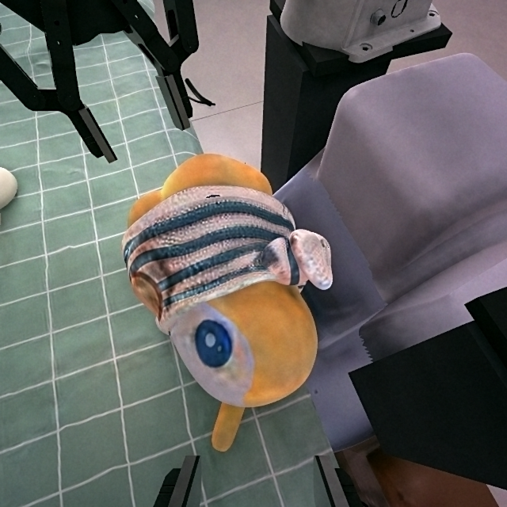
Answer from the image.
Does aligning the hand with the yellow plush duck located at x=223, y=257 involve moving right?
nope
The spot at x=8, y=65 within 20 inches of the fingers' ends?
yep
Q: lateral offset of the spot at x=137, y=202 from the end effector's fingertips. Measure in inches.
3.2 inches to the left
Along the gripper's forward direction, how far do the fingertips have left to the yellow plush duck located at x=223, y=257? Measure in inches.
roughly 1.6 inches
